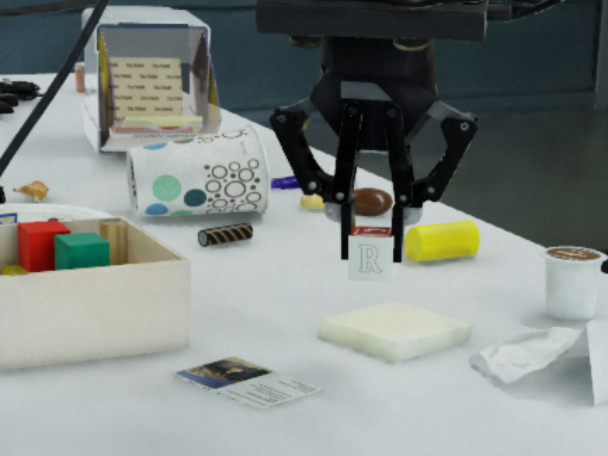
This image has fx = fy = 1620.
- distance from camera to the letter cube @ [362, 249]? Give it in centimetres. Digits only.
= 106.0
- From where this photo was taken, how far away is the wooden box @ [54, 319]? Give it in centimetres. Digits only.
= 105.5
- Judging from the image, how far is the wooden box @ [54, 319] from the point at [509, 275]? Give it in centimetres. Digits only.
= 41.2
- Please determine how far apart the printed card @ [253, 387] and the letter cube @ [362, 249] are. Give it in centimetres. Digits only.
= 11.8
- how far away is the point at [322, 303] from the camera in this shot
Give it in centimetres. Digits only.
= 121.4
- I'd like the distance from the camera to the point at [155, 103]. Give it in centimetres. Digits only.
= 171.7
